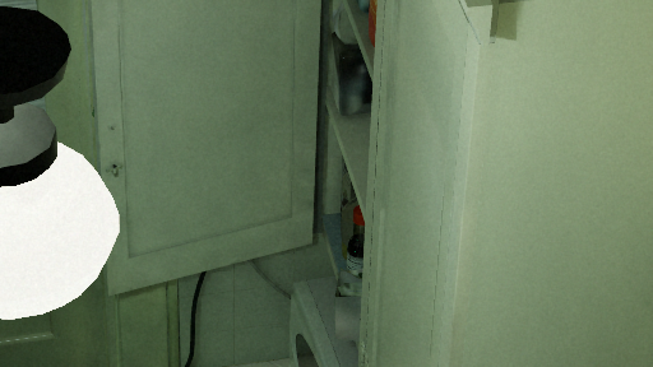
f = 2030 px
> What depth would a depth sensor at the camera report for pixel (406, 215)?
Roughly 2.97m from the viewpoint.
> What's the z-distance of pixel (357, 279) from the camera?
Around 3.53m.
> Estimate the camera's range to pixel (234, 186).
Around 3.60m.
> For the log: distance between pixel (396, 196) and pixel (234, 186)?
My estimate is 0.64m.
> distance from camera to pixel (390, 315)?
Somewhere near 3.16m.
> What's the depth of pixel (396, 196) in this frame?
Around 3.02m.
